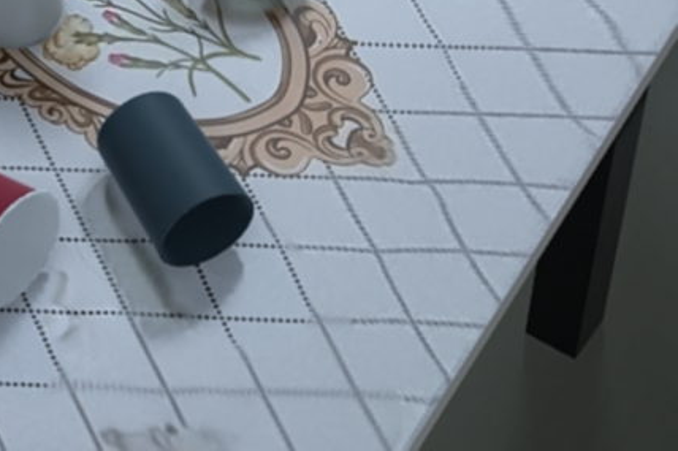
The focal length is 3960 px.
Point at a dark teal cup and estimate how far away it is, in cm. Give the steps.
Position in the image: (140, 157)
Edges: (128, 99), (220, 253)
Size in pixels = √((220 - 128)² + (253 - 99)²) = 179 px
Real size ≈ 12.0 cm
Distance = focal length × real size / size in pixels = 3960 × 12.0 / 179 = 265.5 cm
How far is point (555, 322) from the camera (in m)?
3.417
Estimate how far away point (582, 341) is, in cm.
343.0
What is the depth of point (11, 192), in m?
2.577
